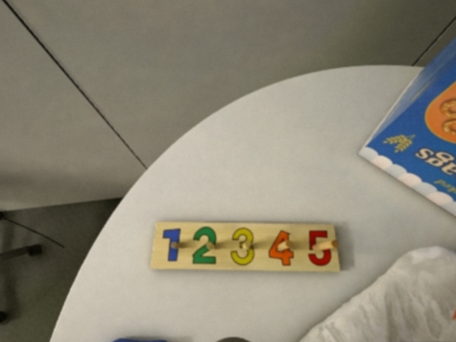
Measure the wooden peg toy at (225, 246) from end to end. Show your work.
Real span ≈ 20.1 cm
Edge pixels: (153, 245), (336, 248)
Apparent span = √((336 - 153)² + (248 - 245)²) = 183 px
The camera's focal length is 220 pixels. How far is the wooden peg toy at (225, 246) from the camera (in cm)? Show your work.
Depth = focal length · real span / apparent span = 220 · 20.1 / 183 = 24.2 cm
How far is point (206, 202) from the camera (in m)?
0.293
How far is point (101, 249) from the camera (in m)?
0.273
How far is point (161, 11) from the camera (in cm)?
45.2
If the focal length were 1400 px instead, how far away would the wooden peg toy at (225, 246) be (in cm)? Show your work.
Depth = focal length · real span / apparent span = 1400 · 20.1 / 183 = 153.8 cm
